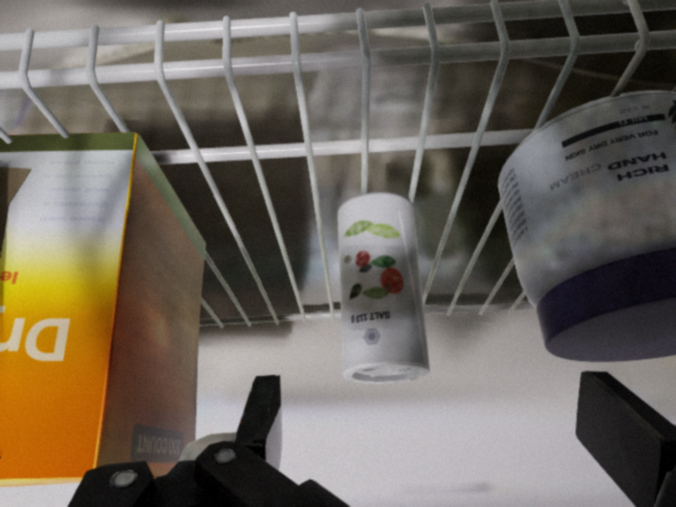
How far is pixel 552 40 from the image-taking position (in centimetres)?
19.7

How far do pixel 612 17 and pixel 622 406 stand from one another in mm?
654

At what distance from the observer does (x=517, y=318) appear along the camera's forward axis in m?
0.485

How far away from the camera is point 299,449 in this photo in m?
0.443

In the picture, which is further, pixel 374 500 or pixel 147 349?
pixel 374 500

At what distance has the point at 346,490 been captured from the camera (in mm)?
428

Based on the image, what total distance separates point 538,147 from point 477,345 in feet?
0.922

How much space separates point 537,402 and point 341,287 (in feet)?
0.887

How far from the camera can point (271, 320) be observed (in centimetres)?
46.6

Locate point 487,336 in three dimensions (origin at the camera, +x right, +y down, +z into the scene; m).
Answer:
(0.132, 0.073, 0.479)

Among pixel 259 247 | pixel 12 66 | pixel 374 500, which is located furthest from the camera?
pixel 12 66

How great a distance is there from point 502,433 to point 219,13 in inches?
22.58

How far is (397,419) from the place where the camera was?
1.478ft

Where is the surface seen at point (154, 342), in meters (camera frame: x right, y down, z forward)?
(-0.077, 0.038, 0.227)

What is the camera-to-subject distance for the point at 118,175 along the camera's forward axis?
0.216m

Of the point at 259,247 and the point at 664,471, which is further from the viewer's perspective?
the point at 259,247

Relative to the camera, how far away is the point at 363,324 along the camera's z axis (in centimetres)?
24.6
